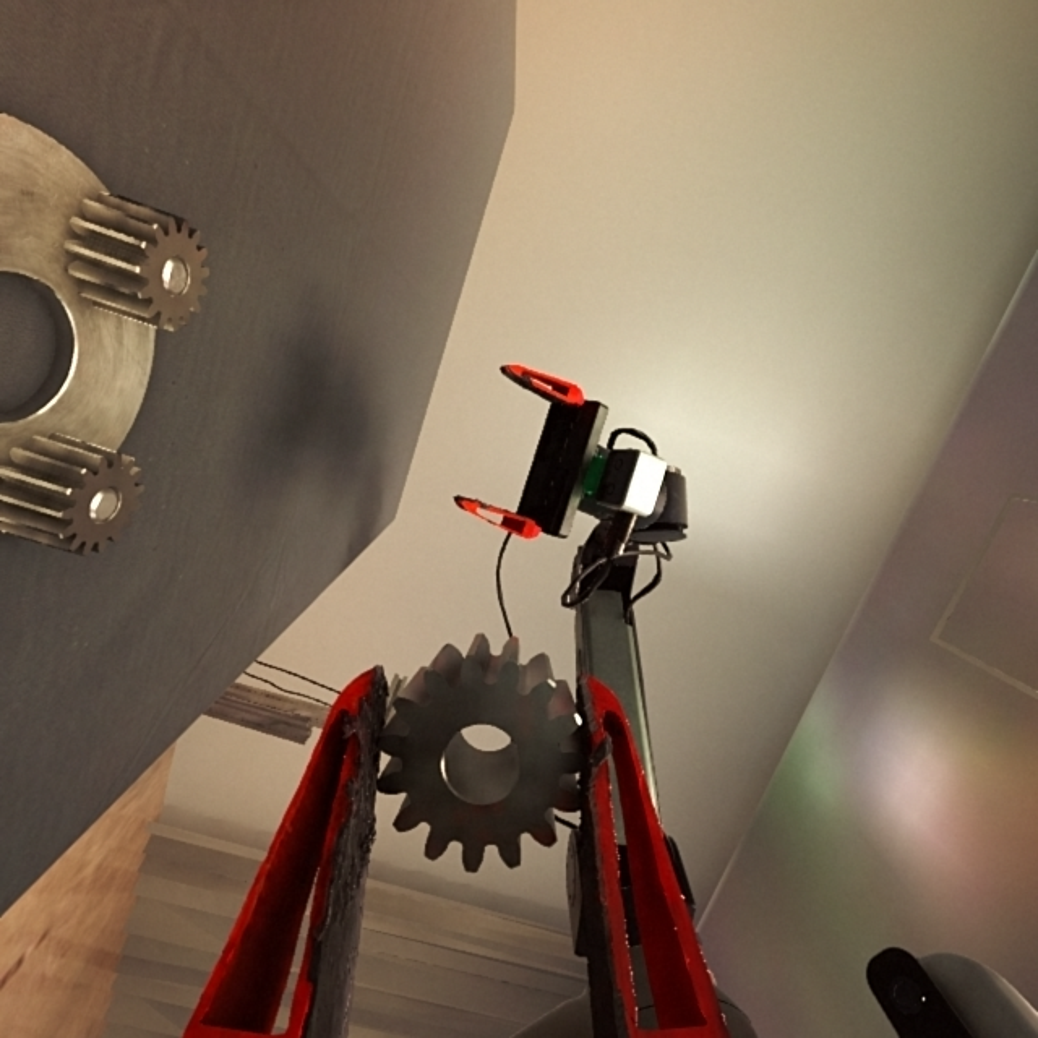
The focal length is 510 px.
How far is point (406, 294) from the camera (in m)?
0.67
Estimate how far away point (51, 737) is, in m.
0.27
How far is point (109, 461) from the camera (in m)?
0.20
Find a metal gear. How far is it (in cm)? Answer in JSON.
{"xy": [464, 798], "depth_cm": 10.1}
